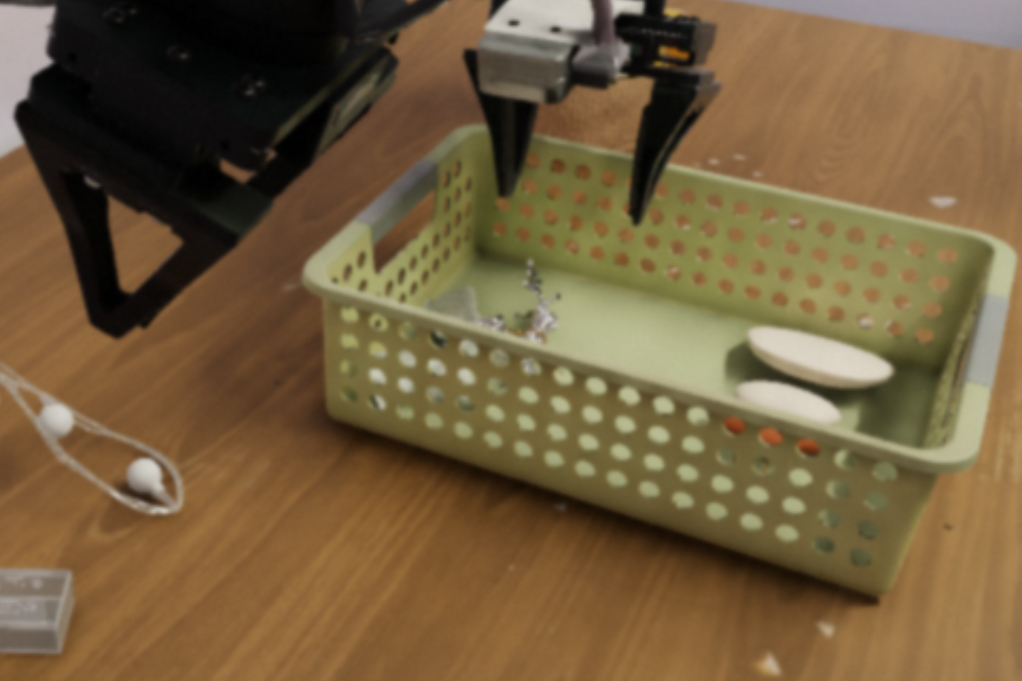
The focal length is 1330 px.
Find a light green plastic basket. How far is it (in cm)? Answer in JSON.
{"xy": [637, 321], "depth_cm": 74.1}
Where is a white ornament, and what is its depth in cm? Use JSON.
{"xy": [798, 363], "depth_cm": 66.3}
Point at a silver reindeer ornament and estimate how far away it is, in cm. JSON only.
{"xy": [541, 321], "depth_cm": 70.5}
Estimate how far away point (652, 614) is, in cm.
55.4
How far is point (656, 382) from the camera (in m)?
0.549
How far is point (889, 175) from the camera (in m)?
0.914
